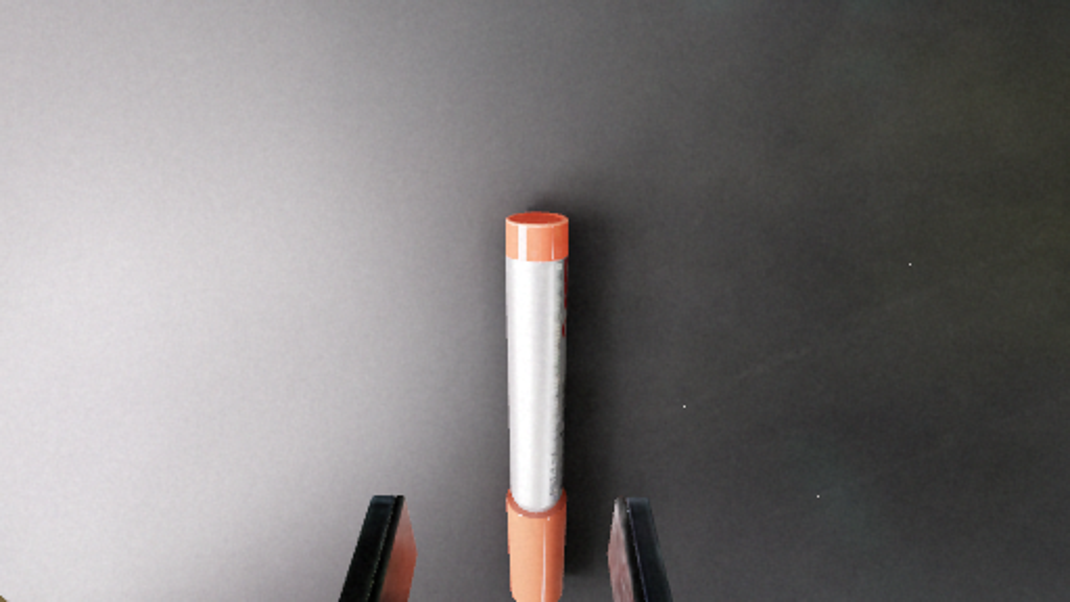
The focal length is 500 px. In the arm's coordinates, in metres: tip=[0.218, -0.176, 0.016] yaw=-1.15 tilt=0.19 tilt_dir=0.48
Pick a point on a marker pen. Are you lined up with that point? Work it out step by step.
Marker pen: pixel (533, 312)
Going straight down, the gripper lands at: (520, 416)
Gap right in the picture ≈ 0.004 m
Gap up in the picture ≈ 0.033 m
Picture right, in the arm's axes = (cos(yaw), sin(yaw)) = (cos(-1.15), sin(-1.15)) = (0.408, -0.913)
Picture up, in the arm's axes = (-sin(yaw), cos(yaw)) = (0.913, 0.408)
Move = gap right × picture right + gap up × picture up = 0.004 × (0.408, -0.913) + 0.033 × (0.913, 0.408) = (0.032, 0.010) m
New position = tip + move = (0.218, -0.176) + (0.032, 0.010) = (0.250, -0.166) m
Length of the move = √(0.032² + 0.010²) = 0.034 m
Lined up (within 0.02 m)? 0.034 ≥ 0.02, so no
